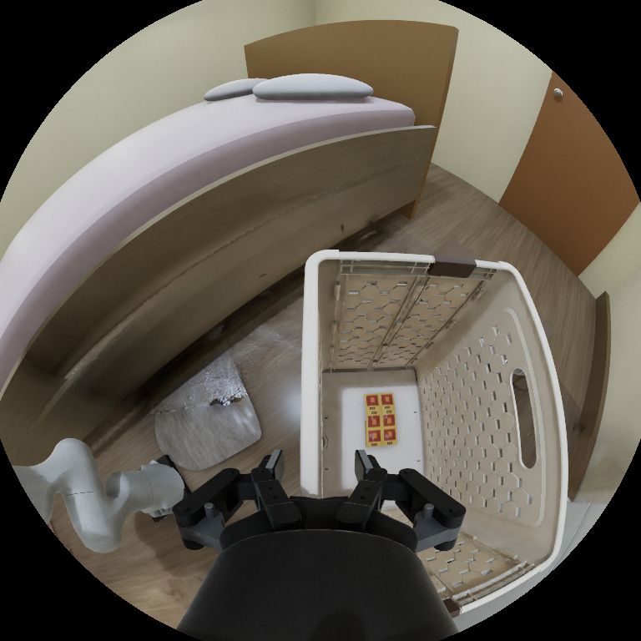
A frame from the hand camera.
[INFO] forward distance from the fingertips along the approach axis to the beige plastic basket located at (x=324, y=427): 41.1 cm
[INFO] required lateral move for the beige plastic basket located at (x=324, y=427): right
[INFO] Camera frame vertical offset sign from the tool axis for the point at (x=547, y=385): up
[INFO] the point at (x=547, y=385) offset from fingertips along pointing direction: 1.0 cm
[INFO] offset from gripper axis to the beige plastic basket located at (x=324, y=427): right by 1.0 cm and down by 10.2 cm
